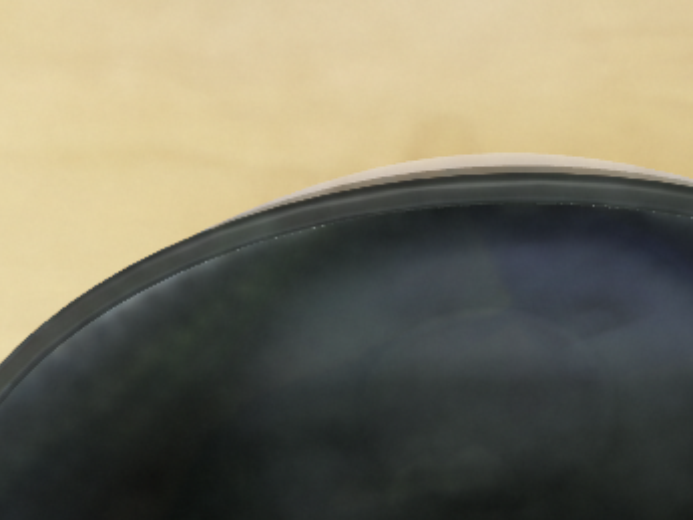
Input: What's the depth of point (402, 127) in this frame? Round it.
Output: About 13 centimeters
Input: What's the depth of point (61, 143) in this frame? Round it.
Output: About 15 centimeters
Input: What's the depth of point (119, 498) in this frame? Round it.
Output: About 12 centimeters
